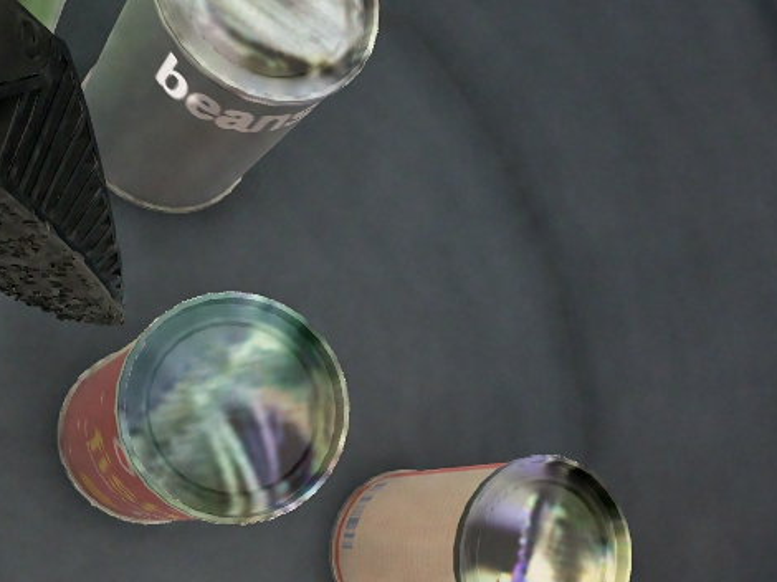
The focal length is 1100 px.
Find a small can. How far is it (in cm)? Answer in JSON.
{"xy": [230, 425], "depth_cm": 24.3}
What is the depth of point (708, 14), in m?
0.309
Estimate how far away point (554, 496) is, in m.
0.283
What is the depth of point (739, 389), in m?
0.339
